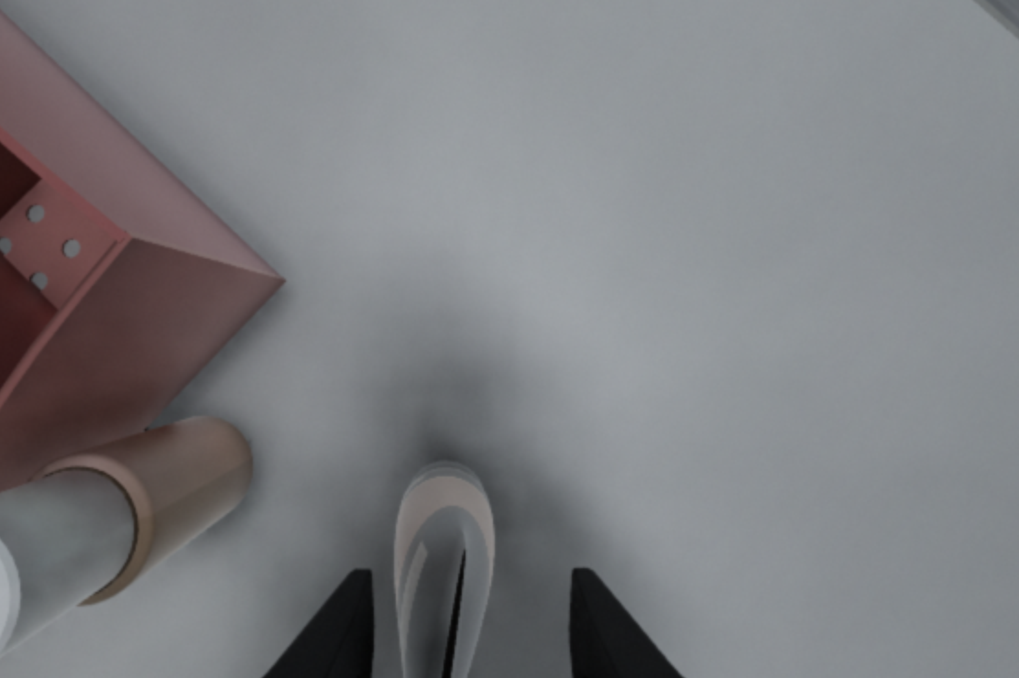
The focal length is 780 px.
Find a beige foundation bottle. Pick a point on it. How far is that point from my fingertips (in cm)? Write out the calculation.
Where the fingertips would meet: at (471, 599), depth ≈ 12.4 cm
Beige foundation bottle: at (189, 484), depth ≈ 18.2 cm
Ahead = object depth − fingertip depth = 18.2 − 12.4 = 5.8 cm
Right of the fingertips ≈ -6.6 cm
Down from the fingertips ≈ 0.1 cm
Total distance = √(ahead² + right² + down²) = √(5.8² + (-6.6)² + 0.1²) = 8.8 cm
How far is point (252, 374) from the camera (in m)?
0.240
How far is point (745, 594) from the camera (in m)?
0.231
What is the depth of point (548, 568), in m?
0.232
